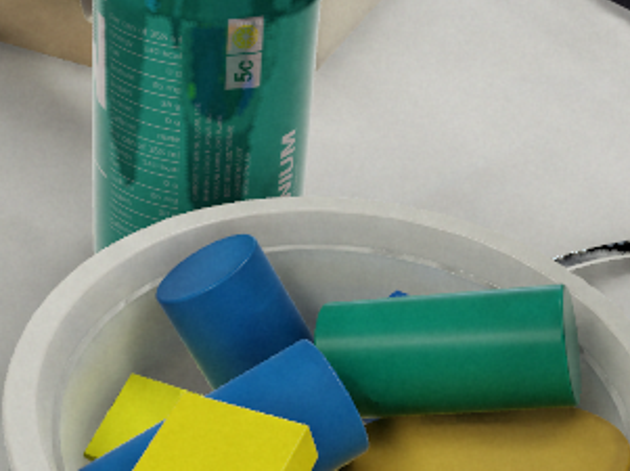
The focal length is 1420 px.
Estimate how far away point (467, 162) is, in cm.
52.4
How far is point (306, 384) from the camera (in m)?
0.312
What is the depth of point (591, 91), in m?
0.577
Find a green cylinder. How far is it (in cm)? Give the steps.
Pixel: (434, 335)
Edge pixels: (442, 293), (452, 414)
Apparent size = sqrt((452 - 442)^2 + (414 - 293)^2) = 121 px
True size ≈ 2.9 cm
Distance = focal length * true size / apparent size = 1420 * 2.9 / 121 = 34.0 cm
